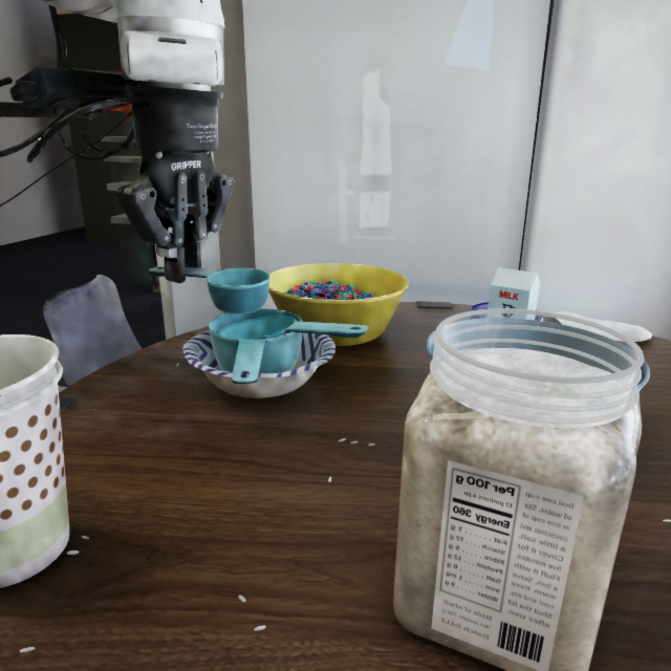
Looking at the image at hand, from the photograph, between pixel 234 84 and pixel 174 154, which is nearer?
pixel 174 154

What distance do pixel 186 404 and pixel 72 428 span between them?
0.314 ft

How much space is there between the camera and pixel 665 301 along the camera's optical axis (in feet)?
5.876

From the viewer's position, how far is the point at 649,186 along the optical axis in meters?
1.692

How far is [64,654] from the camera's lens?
26.6cm

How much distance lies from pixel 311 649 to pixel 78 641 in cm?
11.6

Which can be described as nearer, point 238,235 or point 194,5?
point 194,5

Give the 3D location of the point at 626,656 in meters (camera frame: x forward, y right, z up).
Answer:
(0.269, 0.142, -0.157)

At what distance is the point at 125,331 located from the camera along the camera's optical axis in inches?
81.51

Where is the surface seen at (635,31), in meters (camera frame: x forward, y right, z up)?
(1.572, 0.859, 0.868)

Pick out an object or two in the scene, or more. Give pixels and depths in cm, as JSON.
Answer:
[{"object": "teal utensil", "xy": [241, 293], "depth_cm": 50.6}, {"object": "big jar", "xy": [529, 424], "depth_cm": 22.2}]

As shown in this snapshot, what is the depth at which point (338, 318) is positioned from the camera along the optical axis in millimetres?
606

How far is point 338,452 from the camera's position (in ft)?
1.430

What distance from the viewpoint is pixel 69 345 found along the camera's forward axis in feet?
5.968

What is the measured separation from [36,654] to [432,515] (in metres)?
0.203

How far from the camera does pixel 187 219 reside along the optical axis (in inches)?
22.13

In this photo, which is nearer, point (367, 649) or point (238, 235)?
point (367, 649)

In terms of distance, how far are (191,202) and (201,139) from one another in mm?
67
